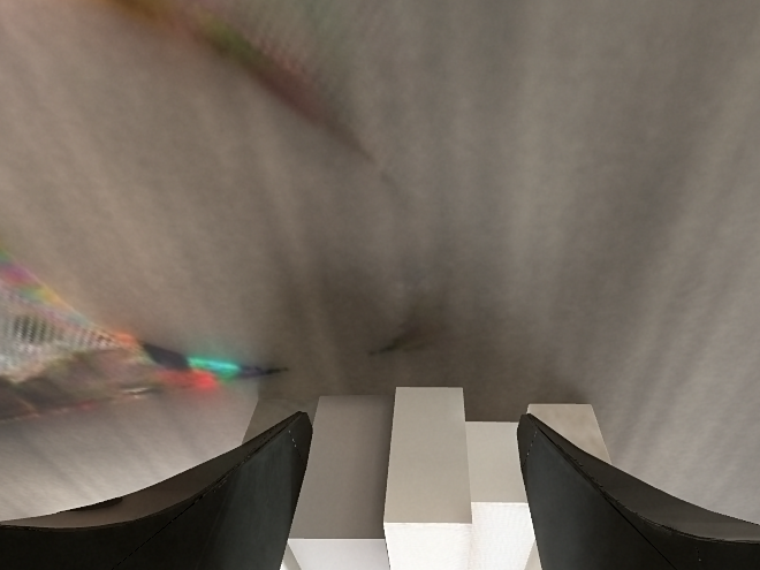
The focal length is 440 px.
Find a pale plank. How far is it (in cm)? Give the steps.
Location: (427, 454)
Edges: (389, 560), (467, 560)
Size in the image = 467 - 389 = 78 px
Actual size ~ 2.5 cm
Distance = focal length * actual size / size in the image = 440 * 2.5 / 78 = 14.1 cm
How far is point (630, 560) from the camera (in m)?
0.073
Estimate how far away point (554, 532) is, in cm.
11.1
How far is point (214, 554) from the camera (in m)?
0.088
